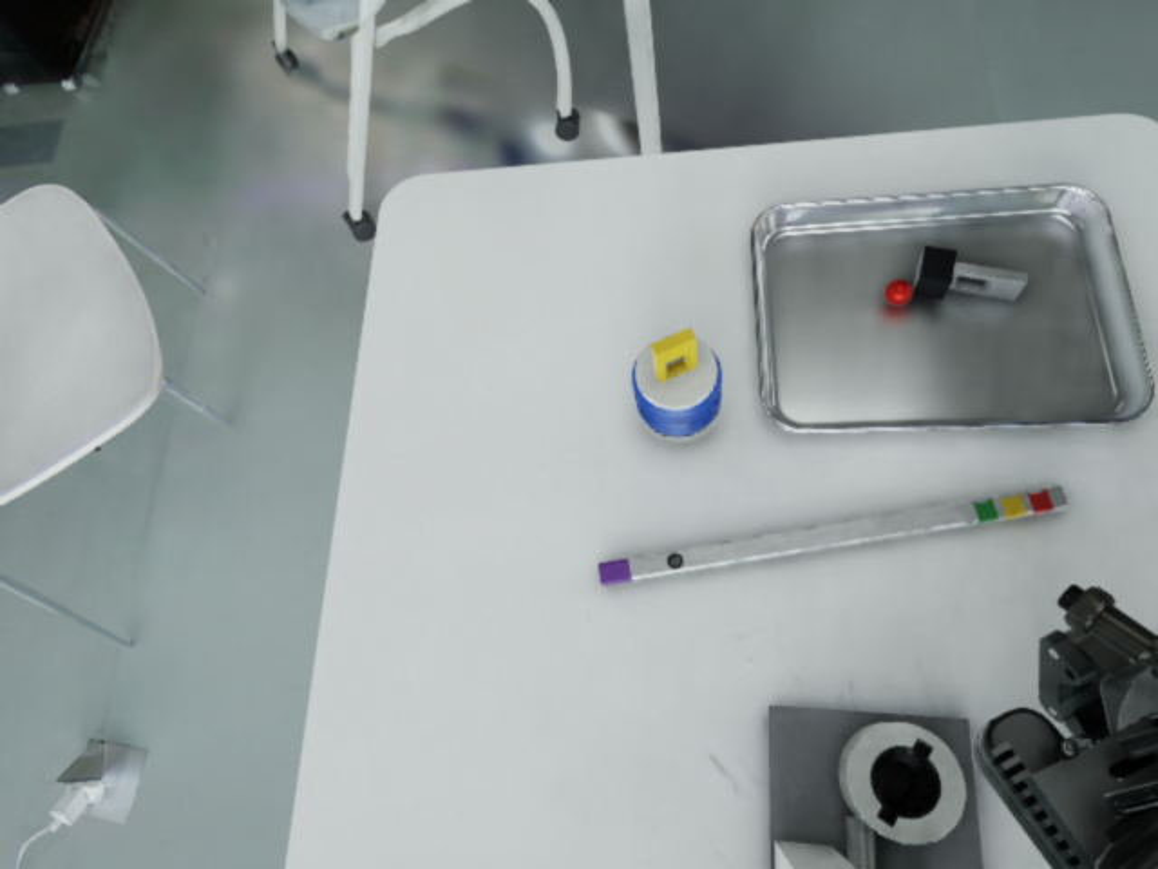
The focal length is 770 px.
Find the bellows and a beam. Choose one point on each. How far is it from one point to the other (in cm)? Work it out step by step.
Bellows: pixel (688, 379), depth ≈ 46.9 cm
Beam: pixel (939, 513), depth ≈ 47.1 cm
Difference in the image plane ≈ 17.4 cm
Depth difference = 47.1 - 46.9 = 0.2 cm
Straight-line distance = √(difference in the image plane² + depth difference²) = √(17.4² + 0.2²) = 17.4 cm
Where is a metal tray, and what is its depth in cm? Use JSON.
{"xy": [880, 373], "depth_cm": 51.9}
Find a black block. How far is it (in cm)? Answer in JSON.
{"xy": [929, 276], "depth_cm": 51.4}
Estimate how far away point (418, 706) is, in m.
0.488
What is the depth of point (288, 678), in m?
1.272
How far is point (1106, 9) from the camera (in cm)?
149.6
